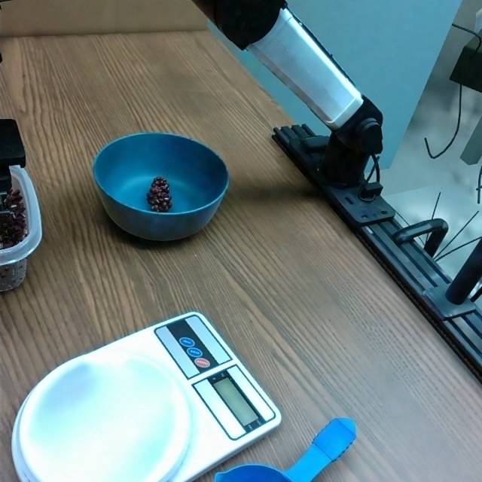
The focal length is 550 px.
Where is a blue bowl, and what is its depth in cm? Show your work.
Position in the image: (138, 154)
Opposite edges: (97, 186), (227, 186)
Size in pixels = 227 - 97 = 130 px
Actual size ~ 16.2 cm
Distance from the camera = focal length * actual size / size in pixels = 550 * 16.2 / 130 = 68.5 cm
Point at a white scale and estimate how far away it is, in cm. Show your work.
Position in the image: (117, 396)
Opposite edges: (15, 469), (247, 372)
Size in pixels = sqrt((247 - 15)**2 + (469 - 372)**2) = 251 px
Actual size ~ 22.2 cm
Distance from the camera = focal length * actual size / size in pixels = 550 * 22.2 / 251 = 48.6 cm
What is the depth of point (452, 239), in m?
1.98
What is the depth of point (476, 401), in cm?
58.9
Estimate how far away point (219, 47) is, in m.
1.12
